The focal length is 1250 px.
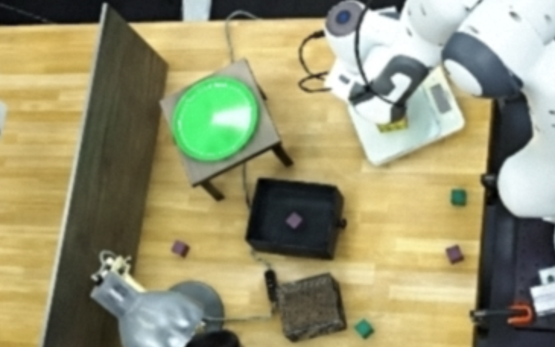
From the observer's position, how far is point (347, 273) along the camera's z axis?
7.957 ft

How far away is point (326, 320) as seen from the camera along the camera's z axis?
2340 millimetres

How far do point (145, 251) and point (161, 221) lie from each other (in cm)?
7.2

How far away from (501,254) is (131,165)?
760mm

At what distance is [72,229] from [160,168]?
1.143ft

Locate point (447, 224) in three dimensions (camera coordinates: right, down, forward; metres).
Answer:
(0.325, 0.097, 2.401)

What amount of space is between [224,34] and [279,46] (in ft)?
0.433

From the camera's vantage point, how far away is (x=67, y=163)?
269.7 cm

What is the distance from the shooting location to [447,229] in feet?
7.868

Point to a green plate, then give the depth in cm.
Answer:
(215, 111), 245.7 cm

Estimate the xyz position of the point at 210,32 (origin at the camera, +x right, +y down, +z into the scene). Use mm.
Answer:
(-145, -305, 2707)

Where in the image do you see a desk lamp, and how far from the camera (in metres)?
(145, 314), 1.996 metres

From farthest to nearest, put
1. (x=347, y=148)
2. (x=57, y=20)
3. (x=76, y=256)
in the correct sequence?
(x=57, y=20), (x=347, y=148), (x=76, y=256)

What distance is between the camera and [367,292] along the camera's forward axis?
240.0cm

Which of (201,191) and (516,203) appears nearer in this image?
(516,203)

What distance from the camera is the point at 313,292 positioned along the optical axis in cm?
236.5

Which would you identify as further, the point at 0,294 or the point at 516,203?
the point at 0,294

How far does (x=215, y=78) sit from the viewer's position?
8.131 feet

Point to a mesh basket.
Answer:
(301, 315)

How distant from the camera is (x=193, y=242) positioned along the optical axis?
2543 mm

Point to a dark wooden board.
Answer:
(117, 169)

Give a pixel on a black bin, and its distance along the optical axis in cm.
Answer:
(312, 242), 245.8 cm
